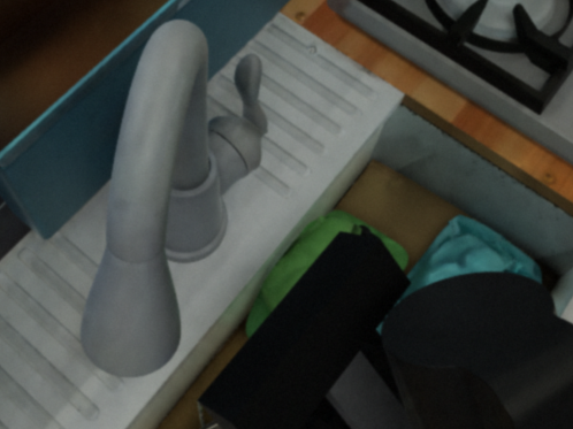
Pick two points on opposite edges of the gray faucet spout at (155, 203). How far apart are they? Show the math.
Real size ≈ 12.9 cm
Opposite edges: (121, 377), (192, 23)
Size in pixels = √((192 − 121)² + (377 − 23)²) = 361 px
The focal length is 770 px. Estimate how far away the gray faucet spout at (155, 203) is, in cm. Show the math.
Distance from the camera = focal length × real size ÷ size in pixels = 770 × 12.9 ÷ 361 = 27.5 cm
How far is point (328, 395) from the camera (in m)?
0.294
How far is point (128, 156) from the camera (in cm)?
24.1
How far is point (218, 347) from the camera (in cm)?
51.4
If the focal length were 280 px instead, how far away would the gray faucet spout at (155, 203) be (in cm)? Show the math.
Distance from the camera = focal length × real size ÷ size in pixels = 280 × 12.9 ÷ 361 = 10.0 cm
